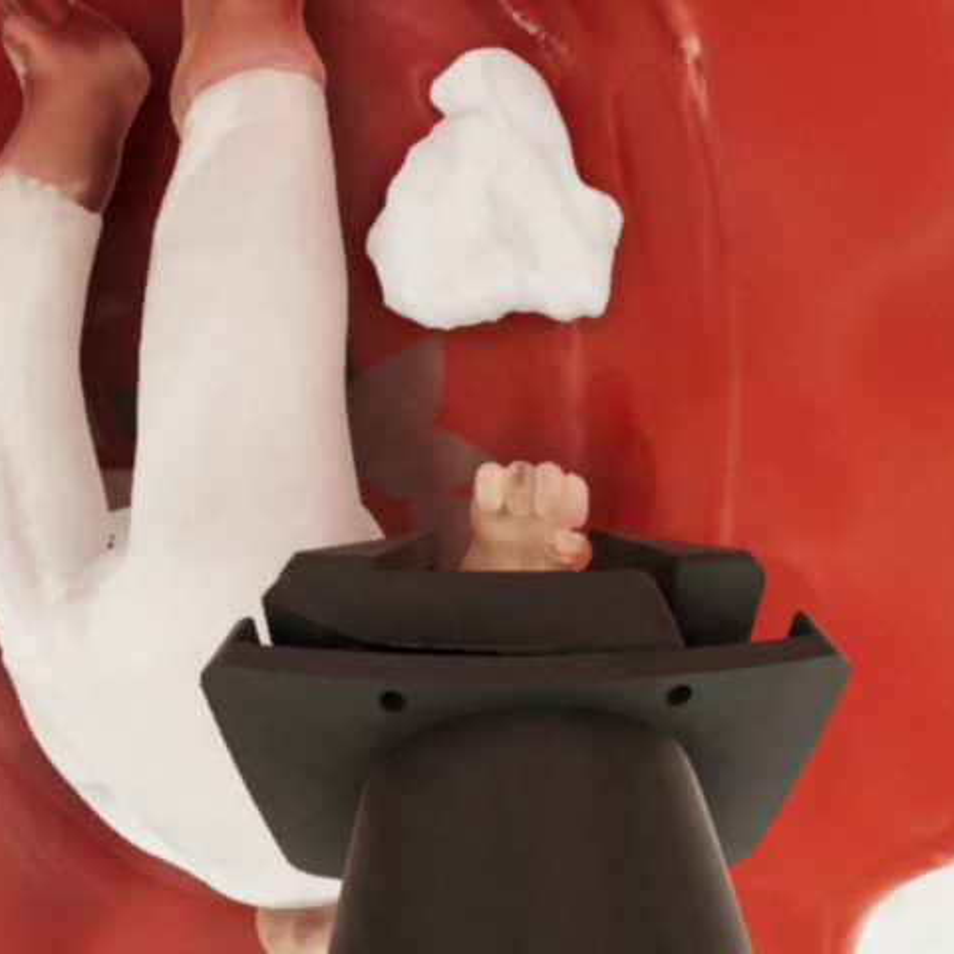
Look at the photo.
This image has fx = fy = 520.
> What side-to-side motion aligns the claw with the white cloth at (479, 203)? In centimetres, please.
1.1 cm to the left
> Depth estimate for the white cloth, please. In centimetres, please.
about 14.5 cm
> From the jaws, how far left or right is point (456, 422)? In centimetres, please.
2.1 cm to the left
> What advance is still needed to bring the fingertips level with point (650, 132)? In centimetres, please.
about 2.1 cm
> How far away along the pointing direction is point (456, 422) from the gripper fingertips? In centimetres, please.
about 3.6 cm
